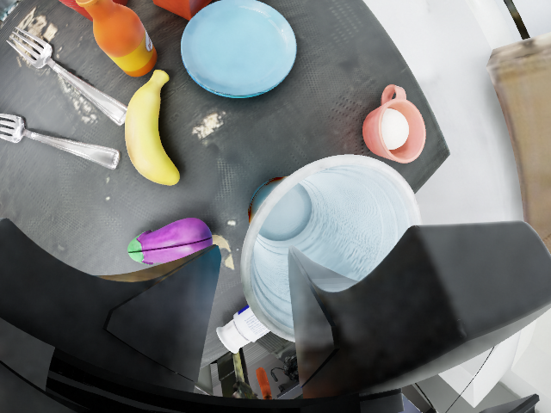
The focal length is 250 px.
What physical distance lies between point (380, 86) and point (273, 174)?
0.498ft

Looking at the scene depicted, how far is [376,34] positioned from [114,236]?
340mm

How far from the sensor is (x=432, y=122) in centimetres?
25.3

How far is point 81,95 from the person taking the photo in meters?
0.163

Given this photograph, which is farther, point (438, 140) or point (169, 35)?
point (438, 140)

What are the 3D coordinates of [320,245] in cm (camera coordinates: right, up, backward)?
(3.7, -3.2, -20.1)

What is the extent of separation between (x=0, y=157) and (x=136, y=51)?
0.671 feet

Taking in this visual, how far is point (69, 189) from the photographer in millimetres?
176

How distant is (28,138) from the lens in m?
0.153

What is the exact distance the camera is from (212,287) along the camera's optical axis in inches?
4.49

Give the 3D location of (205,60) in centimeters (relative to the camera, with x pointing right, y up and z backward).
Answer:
(-5.9, 12.2, -17.9)

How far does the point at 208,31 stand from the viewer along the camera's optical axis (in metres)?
0.174

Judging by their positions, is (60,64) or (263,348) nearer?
(60,64)

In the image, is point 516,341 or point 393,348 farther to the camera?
point 516,341

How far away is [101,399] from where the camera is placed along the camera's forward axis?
2.1 cm

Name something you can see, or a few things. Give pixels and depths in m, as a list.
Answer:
- pink cup (369,130): 0.209 m
- fork (107,157): 0.181 m
- orange bottle (128,49): 0.123 m
- blue plate (261,35): 0.186 m
- yellow banana toy (141,154): 0.163 m

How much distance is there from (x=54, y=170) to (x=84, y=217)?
56 millimetres

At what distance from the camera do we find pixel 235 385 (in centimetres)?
34.7
